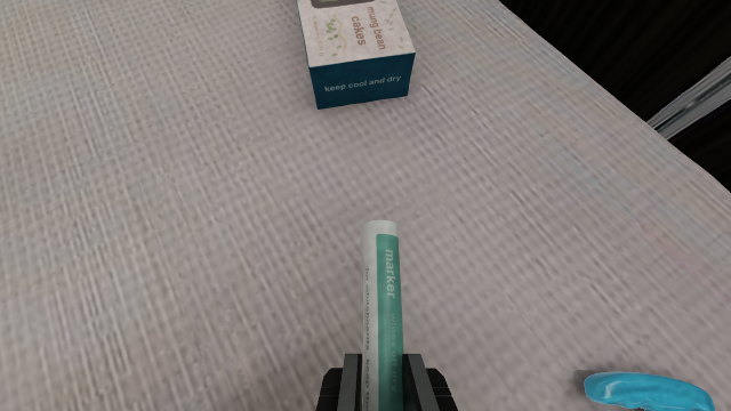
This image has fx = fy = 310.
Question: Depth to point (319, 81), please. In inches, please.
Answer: 10.9 inches.

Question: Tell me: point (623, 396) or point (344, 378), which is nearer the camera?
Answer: Point (344, 378).

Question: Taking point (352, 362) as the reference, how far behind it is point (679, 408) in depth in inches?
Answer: 3.0 inches.

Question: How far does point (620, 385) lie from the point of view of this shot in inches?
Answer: 7.6 inches.

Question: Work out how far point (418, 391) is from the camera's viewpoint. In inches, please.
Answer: 3.9 inches.

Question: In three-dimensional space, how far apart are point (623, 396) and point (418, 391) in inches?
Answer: 7.0 inches.

